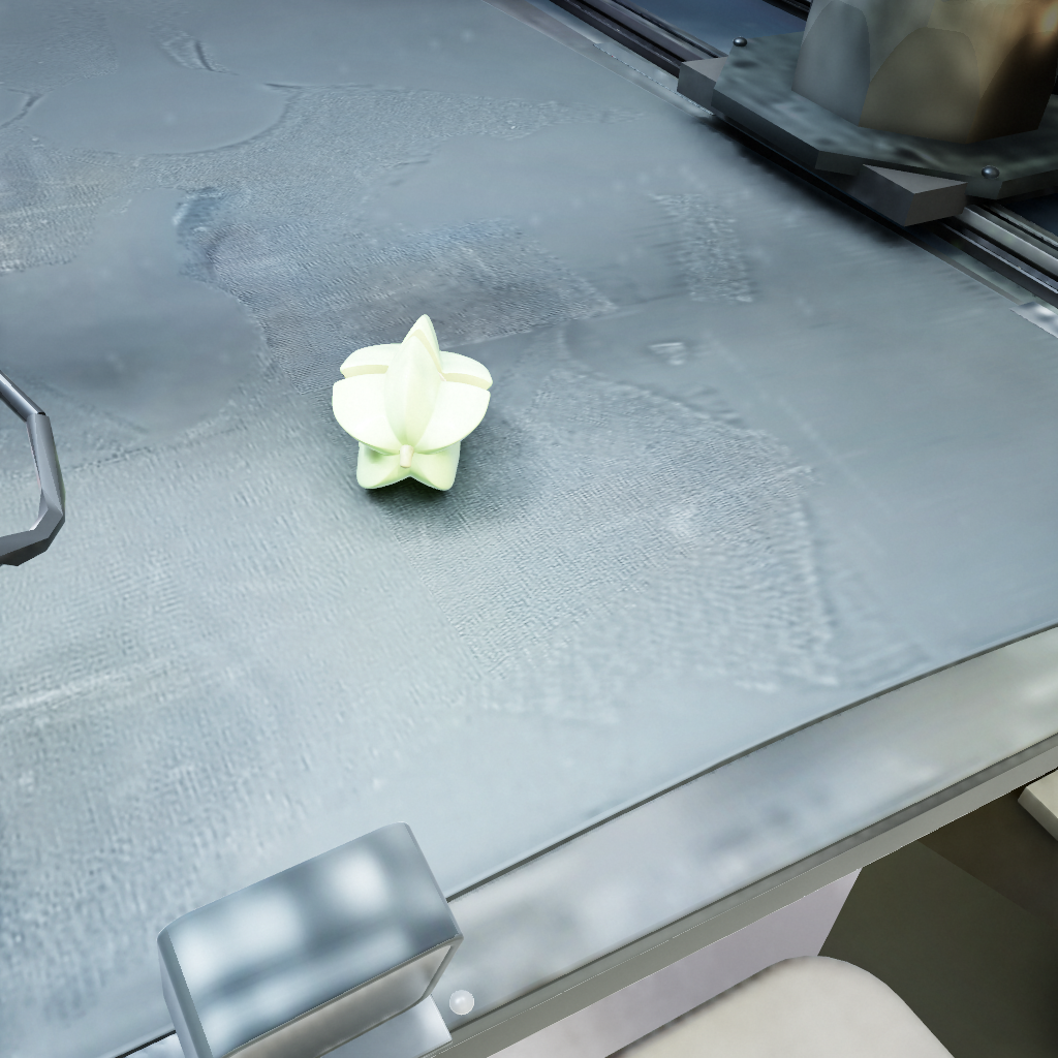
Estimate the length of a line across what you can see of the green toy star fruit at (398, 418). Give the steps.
Real size ≈ 4.5 cm
Edges: (345, 379), (457, 463)
Size in the image = √((457 - 345)² + (463 - 379)²) = 140 px
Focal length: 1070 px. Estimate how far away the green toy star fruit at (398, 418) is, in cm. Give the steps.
Distance from the camera = focal length · real size / size in the image = 1070 · 4.5 / 140 = 34.4 cm
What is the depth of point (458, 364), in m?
0.356
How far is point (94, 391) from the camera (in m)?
0.379
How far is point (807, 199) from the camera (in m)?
0.546
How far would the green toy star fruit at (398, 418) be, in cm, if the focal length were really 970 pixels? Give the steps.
Distance from the camera = focal length · real size / size in the image = 970 · 4.5 / 140 = 31.2 cm
